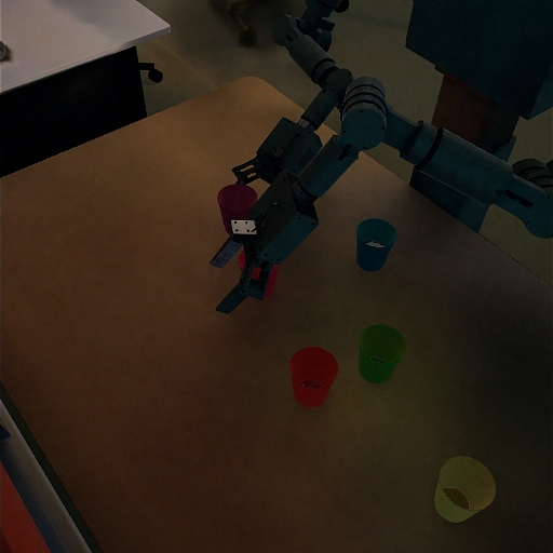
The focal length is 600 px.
For this image, determine the depth of the orange red plastic cup at (310,373). Report lengths in inches. A rough figure will do. Answer: 40
distance from camera to the green plastic cup at (383,361)? Report lengths in inches. A rough figure will do. Answer: 41
Is the distance from the camera to the blue plastic cup at (379,244) smaller than the distance from the camera to the yellow plastic cup at (472,486)? Answer: No.
Is the spot at (237,513) or is the spot at (208,254) the farther one from the camera? Answer: spot at (208,254)
Between the spot at (178,387) and the spot at (329,202), which is at greater depth? Answer: spot at (329,202)
